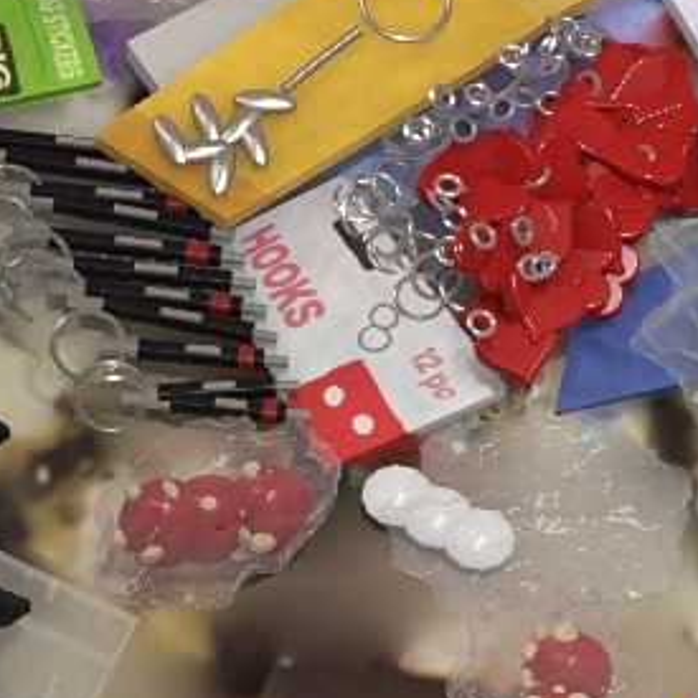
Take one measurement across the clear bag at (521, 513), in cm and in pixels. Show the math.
Real size ≈ 10.7 cm
Edges: (366, 508), (690, 519)
Size in the image = √((690 − 366)² + (519 − 508)²) = 324 px
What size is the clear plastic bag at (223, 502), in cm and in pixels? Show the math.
Real size ≈ 8.6 cm
Edges: (94, 583), (323, 441)
Size in the image = √((323 − 94)² + (583 − 441)²) = 269 px
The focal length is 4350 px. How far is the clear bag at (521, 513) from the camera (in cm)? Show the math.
Distance from the camera = focal length × real size / size in the image = 4350 × 10.7 / 324 = 143.7 cm
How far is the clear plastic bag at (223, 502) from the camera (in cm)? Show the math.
Distance from the camera = focal length × real size / size in the image = 4350 × 8.6 / 269 = 139.1 cm
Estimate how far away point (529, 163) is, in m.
1.450
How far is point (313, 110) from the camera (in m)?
1.454
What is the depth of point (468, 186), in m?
1.456
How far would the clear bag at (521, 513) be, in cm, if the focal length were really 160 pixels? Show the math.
Distance from the camera = focal length × real size / size in the image = 160 × 10.7 / 324 = 5.3 cm
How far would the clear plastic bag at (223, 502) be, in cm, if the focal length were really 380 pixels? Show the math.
Distance from the camera = focal length × real size / size in the image = 380 × 8.6 / 269 = 12.1 cm
